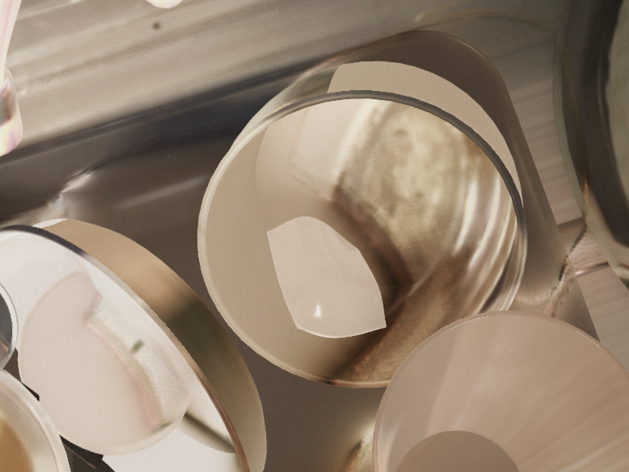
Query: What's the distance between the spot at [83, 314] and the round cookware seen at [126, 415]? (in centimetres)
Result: 6.3
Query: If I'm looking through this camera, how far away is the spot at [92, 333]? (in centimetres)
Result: 95.1
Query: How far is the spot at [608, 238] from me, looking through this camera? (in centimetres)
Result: 93.6
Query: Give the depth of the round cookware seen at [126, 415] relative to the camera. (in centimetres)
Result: 94.5
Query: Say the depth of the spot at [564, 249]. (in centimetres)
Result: 94.0
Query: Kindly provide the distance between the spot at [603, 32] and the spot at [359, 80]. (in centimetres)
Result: 14.6
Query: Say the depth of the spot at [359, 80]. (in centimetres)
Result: 87.9
